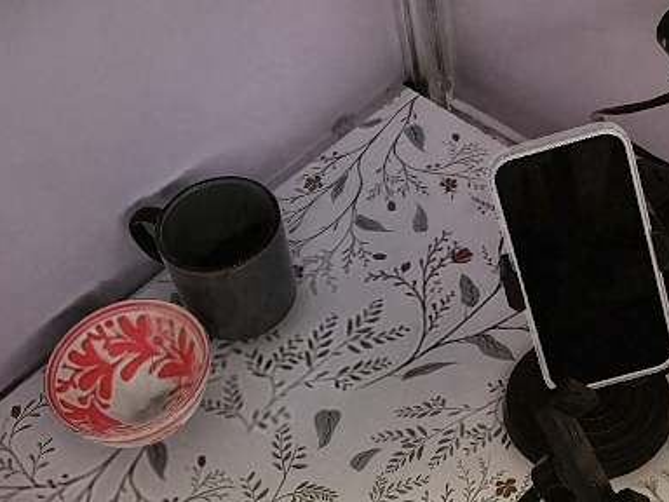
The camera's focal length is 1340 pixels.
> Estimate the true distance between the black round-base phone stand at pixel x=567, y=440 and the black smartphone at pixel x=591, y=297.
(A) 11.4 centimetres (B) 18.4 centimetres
A
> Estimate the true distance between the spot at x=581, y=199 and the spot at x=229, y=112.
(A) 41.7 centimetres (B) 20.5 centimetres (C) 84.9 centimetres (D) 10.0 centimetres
A
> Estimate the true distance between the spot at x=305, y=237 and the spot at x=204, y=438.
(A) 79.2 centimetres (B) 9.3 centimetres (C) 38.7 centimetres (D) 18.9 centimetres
D
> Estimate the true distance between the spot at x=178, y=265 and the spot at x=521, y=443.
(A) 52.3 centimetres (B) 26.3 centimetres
B
